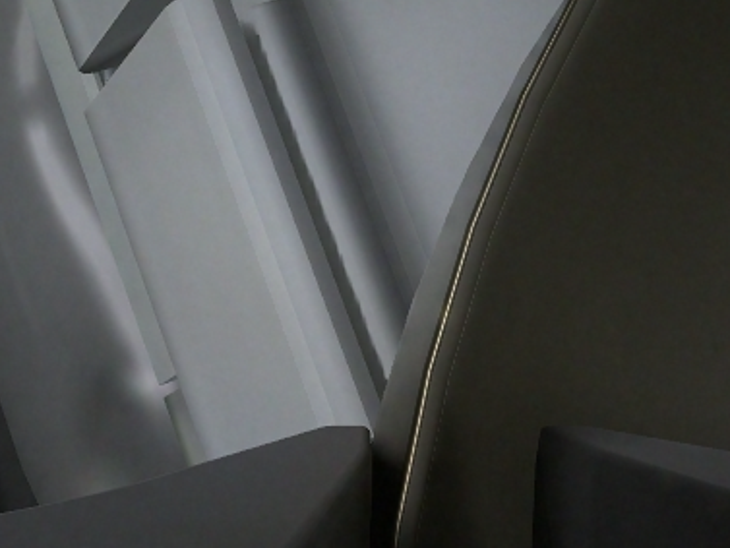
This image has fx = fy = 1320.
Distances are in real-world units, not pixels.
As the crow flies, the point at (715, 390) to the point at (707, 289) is 7mm.
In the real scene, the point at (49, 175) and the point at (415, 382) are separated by 714mm, point to point.
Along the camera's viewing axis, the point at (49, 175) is 736mm out.
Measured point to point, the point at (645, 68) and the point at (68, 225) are 683mm apart.
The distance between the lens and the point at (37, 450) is 733mm.
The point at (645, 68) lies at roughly 73mm from the camera.
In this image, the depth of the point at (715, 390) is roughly 87mm.
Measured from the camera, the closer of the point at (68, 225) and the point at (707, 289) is the point at (707, 289).
